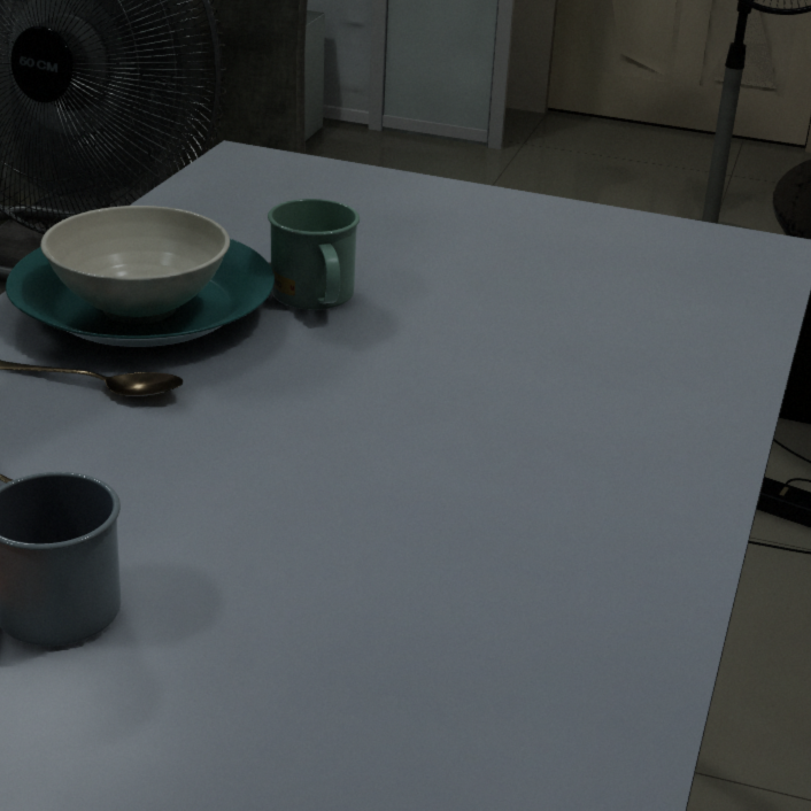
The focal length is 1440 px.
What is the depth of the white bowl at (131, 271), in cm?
125.4
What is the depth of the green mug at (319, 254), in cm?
137.2
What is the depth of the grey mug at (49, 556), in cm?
96.0
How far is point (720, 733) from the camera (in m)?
2.009
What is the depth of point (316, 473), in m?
1.137
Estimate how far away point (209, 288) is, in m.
1.403
